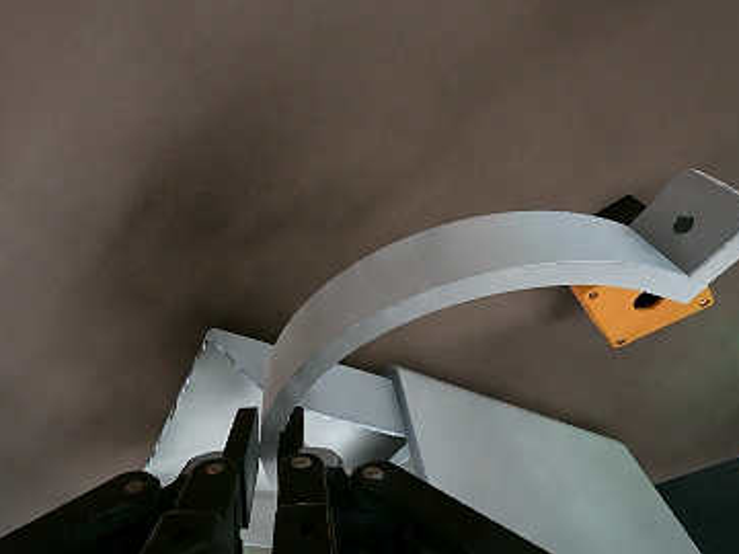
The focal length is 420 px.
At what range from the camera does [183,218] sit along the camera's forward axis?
0.984ft

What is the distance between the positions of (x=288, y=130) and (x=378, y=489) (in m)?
0.234

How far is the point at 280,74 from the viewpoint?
25.0cm

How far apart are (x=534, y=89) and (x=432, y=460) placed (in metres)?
0.284

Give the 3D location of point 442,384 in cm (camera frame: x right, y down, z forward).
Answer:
(7.2, 11.0, 43.8)

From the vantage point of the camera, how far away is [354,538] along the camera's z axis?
101mm

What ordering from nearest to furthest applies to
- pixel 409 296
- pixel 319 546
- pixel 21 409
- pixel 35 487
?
pixel 319 546 < pixel 409 296 < pixel 21 409 < pixel 35 487

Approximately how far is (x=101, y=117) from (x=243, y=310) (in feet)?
0.605

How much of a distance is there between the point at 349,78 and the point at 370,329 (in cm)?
20.5

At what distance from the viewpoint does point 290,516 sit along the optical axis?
82 mm

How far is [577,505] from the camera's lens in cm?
41.0

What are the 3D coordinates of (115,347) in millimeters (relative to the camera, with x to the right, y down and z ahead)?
(-242, 67, 372)

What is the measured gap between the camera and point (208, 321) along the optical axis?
0.366 metres

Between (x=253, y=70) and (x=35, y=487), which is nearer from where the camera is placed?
(x=253, y=70)

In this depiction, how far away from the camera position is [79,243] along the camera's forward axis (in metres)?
0.300

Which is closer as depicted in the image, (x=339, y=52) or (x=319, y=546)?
(x=319, y=546)

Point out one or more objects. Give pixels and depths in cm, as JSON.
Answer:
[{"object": "white curved bracket", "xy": [676, 230], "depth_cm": 11.8}]

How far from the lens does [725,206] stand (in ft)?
0.353
